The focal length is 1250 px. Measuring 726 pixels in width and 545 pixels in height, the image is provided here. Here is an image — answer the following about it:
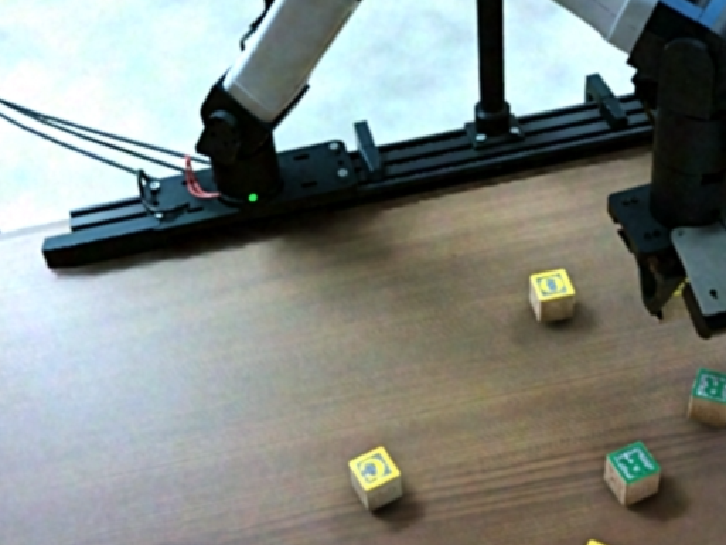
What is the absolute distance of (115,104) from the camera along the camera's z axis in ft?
8.281

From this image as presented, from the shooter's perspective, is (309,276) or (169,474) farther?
(309,276)

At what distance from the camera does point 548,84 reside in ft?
8.059

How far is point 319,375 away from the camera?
1.059m

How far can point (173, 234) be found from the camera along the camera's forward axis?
3.839ft

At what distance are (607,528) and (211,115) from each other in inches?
18.86

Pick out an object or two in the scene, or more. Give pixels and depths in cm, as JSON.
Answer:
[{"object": "wooden block", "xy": [546, 293], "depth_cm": 106.4}]

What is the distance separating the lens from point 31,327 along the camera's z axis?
112.3 cm

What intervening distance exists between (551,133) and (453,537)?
17.62 inches

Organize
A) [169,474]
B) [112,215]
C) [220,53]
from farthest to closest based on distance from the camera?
[220,53]
[112,215]
[169,474]

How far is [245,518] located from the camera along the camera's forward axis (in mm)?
969

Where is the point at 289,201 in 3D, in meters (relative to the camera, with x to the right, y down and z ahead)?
(-0.069, -0.066, 1.169)

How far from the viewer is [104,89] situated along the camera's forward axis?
2.559 meters

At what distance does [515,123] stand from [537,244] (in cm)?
14.3

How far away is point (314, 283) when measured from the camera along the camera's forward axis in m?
1.133

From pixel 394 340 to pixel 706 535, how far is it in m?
0.305

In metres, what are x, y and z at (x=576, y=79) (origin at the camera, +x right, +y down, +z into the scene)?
(0.421, -0.379, 2.458)
